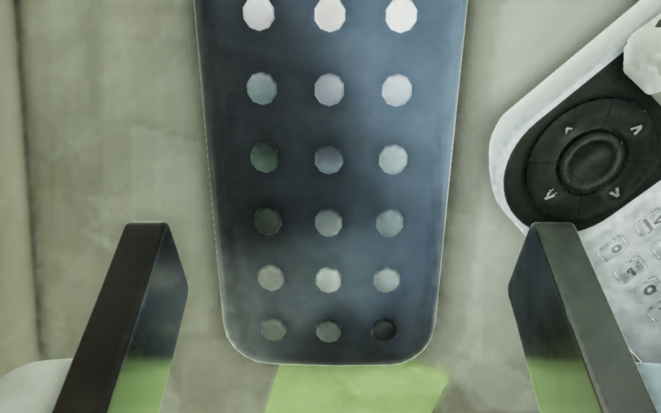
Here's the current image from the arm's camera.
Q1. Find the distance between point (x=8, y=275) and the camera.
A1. 13.9 cm

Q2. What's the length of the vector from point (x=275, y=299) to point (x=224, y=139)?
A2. 4.2 cm

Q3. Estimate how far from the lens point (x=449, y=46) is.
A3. 10.8 cm

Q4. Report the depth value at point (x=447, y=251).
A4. 14.8 cm

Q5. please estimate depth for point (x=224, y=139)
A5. 11.6 cm

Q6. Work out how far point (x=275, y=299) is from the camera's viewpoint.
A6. 13.2 cm

